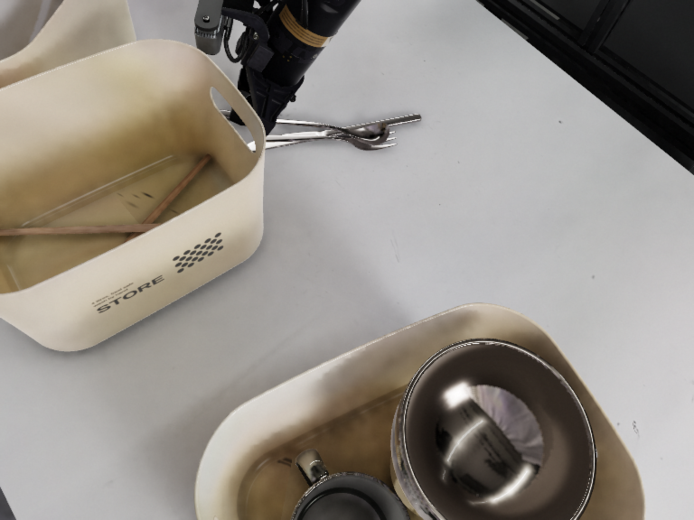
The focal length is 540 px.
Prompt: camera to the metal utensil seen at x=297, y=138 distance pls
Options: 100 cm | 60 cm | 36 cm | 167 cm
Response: 60 cm

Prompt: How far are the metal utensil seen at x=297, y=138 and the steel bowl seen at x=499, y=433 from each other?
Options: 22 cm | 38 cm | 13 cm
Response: 38 cm

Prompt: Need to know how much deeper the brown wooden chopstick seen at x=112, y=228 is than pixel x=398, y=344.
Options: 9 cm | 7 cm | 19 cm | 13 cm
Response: 13 cm

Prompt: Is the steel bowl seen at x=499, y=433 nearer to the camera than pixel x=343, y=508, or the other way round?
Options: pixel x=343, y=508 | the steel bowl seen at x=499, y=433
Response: the steel bowl seen at x=499, y=433

